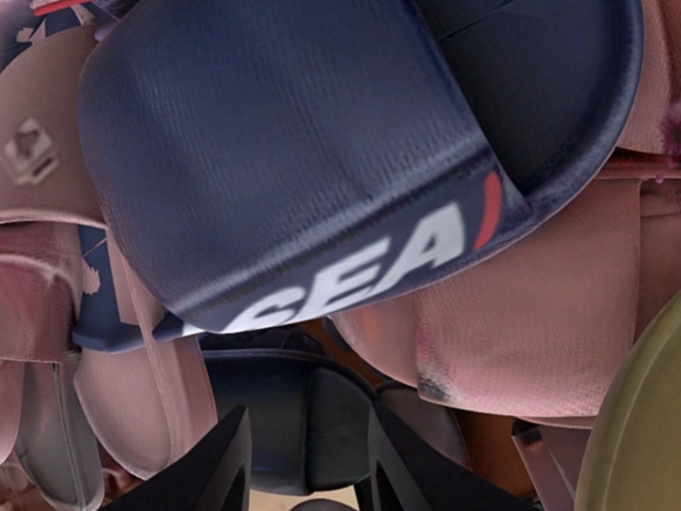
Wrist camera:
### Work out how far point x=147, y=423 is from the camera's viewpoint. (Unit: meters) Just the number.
0.193

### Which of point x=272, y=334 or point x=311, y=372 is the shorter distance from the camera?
point x=311, y=372

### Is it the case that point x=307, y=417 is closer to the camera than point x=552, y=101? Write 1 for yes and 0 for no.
0

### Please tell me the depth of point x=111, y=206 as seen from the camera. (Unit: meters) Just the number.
0.111

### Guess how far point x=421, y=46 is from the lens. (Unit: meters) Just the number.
0.087

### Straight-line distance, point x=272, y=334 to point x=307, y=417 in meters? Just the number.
0.080

